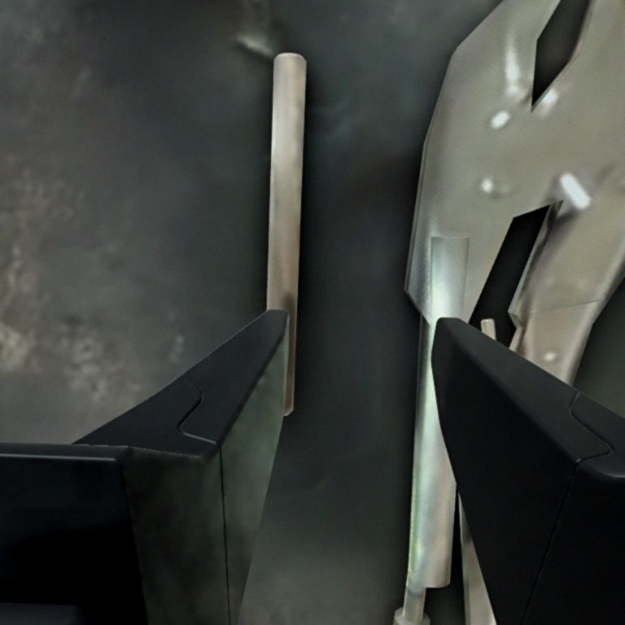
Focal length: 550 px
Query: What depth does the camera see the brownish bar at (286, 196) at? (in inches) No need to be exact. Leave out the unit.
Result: 7
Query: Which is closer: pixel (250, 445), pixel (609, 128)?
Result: pixel (250, 445)
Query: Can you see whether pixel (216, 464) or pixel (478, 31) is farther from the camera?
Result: pixel (478, 31)
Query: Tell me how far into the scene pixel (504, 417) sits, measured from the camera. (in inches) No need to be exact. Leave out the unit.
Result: 3
